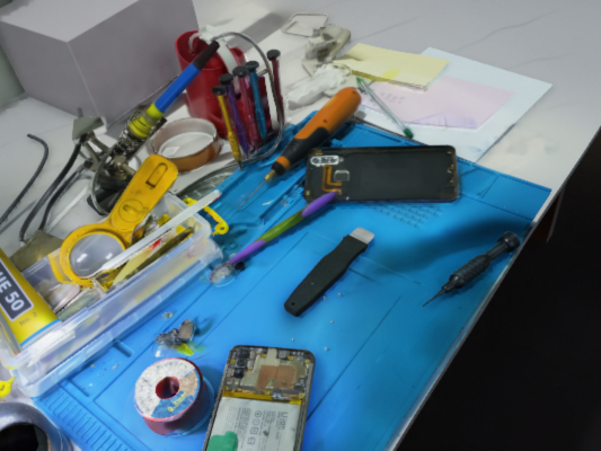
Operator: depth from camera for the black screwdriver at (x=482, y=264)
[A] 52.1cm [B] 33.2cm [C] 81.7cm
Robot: A
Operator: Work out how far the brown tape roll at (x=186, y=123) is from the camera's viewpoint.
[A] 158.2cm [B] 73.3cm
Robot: B
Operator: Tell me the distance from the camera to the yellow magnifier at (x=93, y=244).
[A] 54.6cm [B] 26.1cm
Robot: A
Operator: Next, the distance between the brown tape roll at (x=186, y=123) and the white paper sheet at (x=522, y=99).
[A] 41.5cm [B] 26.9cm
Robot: A
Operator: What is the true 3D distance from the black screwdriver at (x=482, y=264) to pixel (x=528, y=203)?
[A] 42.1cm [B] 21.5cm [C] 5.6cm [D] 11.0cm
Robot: D
